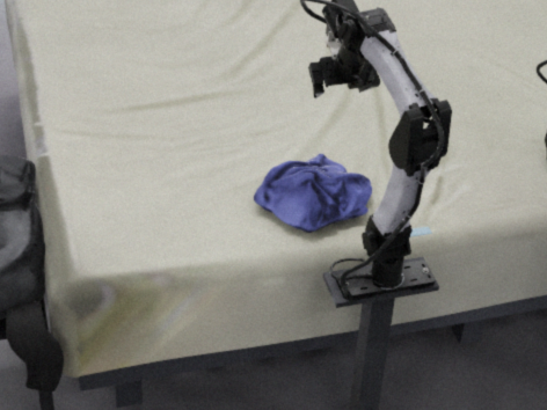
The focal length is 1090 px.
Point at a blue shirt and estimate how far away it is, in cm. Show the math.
Location: (284, 196)
Edge pixels: (269, 170), (357, 216)
Apparent span = sqrt((357 - 269)^2 + (216 - 170)^2) = 99 px
Real span ≈ 22.1 cm
Depth = focal length * real span / apparent span = 1090 * 22.1 / 99 = 243.3 cm
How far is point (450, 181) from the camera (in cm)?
259.0
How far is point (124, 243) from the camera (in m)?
2.291
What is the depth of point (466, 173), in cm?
262.3
